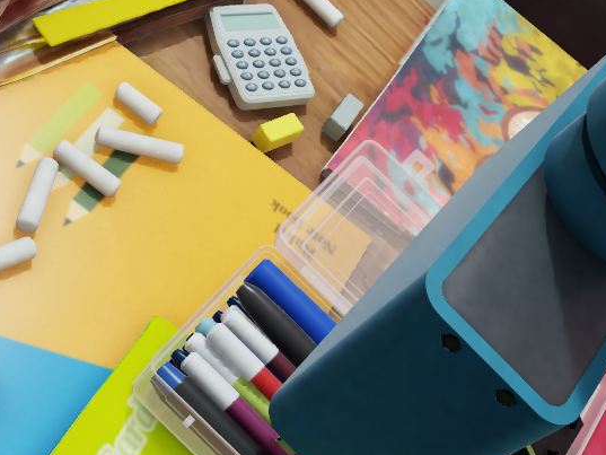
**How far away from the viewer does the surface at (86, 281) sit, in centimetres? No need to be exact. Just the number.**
46

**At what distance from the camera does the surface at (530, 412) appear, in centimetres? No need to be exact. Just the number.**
25

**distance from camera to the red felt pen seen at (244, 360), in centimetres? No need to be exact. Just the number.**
43

